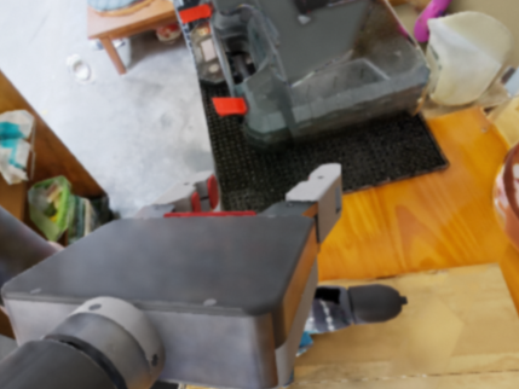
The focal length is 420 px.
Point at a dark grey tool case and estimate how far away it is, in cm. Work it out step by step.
Pixel: (313, 88)
Edge pixels: (225, 76), (402, 23)
Apparent size = √((402 - 225)² + (76 - 23)²) = 185 px
True size ≈ 24.8 cm
Distance from the camera = focal length · true size / apparent size = 420 · 24.8 / 185 = 56.3 cm
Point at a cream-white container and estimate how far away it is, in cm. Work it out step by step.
Pixel: (462, 59)
Edge pixels: (470, 12), (470, 102)
Apparent size = 102 - 12 = 90 px
True size ≈ 11.7 cm
Distance from the camera = focal length · true size / apparent size = 420 · 11.7 / 90 = 54.6 cm
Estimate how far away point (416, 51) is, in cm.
53.9
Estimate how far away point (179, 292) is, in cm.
17.8
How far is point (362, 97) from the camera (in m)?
0.539
